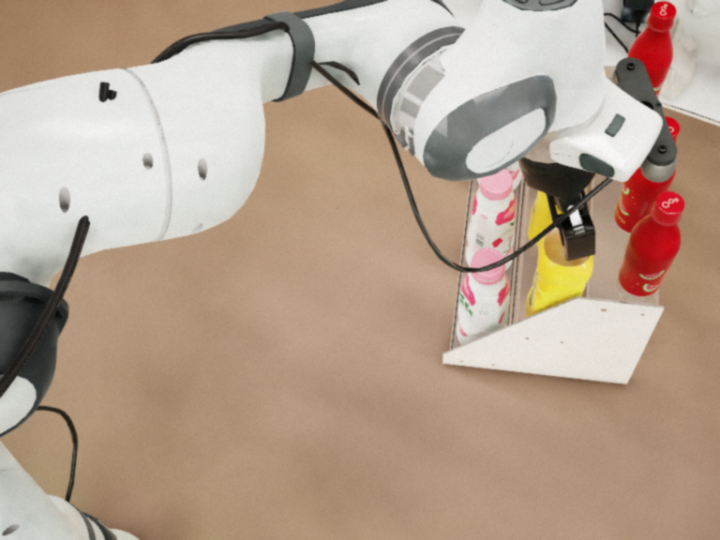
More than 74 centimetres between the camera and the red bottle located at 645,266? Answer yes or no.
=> yes
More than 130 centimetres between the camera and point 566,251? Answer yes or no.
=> no
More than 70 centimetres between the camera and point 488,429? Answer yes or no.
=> yes
